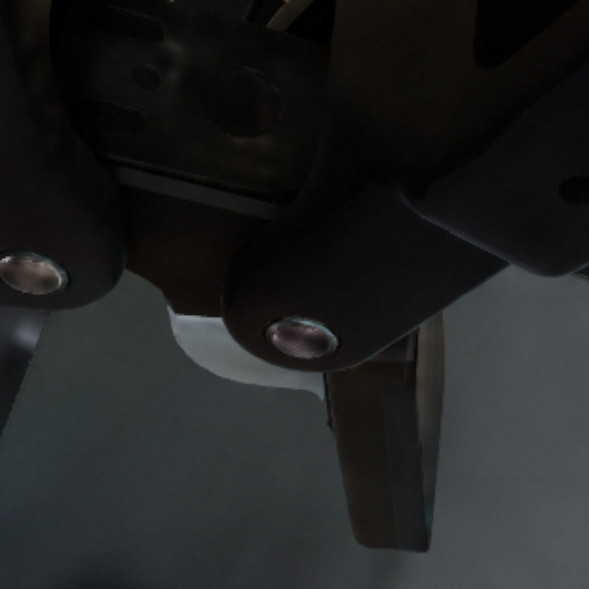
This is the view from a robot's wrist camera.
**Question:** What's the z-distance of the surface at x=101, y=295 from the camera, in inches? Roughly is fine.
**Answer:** 5 inches

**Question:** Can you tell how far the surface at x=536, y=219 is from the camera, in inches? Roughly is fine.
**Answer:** 4 inches

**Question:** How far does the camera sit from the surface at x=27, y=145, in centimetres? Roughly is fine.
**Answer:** 10 centimetres

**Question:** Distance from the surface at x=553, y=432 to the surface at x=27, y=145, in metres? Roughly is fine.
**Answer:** 0.20 metres

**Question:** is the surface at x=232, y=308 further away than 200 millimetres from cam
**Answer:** No

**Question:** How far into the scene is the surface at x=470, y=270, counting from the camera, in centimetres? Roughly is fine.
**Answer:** 11 centimetres

